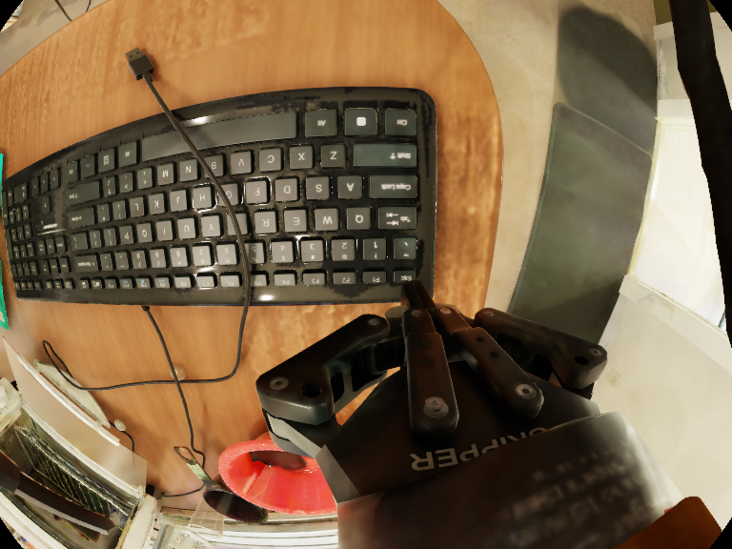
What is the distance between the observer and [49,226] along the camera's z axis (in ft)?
0.542

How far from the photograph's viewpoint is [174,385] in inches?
9.72

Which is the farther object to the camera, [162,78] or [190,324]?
[190,324]

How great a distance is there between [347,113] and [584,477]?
186 millimetres

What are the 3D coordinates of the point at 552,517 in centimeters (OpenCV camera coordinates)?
(2.2, 2.9, 2.3)

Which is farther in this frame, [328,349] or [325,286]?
[325,286]

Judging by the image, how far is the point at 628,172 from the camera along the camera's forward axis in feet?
2.992

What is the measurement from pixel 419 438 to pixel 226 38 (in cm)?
24.6

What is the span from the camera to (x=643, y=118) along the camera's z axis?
83.2 cm

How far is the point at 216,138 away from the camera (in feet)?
0.525

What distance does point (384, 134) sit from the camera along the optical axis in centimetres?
16.9

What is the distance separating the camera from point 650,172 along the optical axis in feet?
2.986

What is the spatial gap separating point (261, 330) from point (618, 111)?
4.890 ft

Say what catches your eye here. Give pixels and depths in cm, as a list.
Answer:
- black cable (137,66): 13.7 cm

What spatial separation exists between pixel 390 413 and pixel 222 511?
15.74 inches

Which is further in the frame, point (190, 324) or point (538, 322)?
point (538, 322)

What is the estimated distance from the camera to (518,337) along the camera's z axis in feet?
0.352

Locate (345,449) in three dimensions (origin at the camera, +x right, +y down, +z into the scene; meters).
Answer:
(-0.005, 0.041, 0.064)
